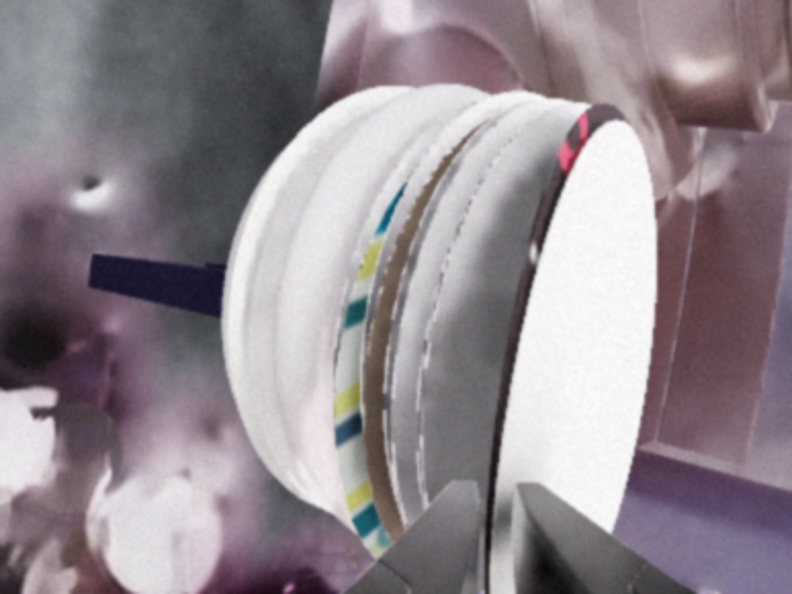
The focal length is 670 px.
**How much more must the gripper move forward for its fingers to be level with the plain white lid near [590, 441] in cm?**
4.6 cm.

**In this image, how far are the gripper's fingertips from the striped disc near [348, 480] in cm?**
4.8 cm.

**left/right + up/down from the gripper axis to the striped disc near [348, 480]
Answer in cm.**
2.9 cm left, 1.3 cm down.

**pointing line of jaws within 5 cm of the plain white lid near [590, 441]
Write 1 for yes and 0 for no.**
1

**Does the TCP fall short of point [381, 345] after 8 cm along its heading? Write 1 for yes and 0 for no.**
0

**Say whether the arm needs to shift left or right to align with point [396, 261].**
Left.

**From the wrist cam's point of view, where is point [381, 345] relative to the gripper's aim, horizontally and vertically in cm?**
2.1 cm left, 1.9 cm up.

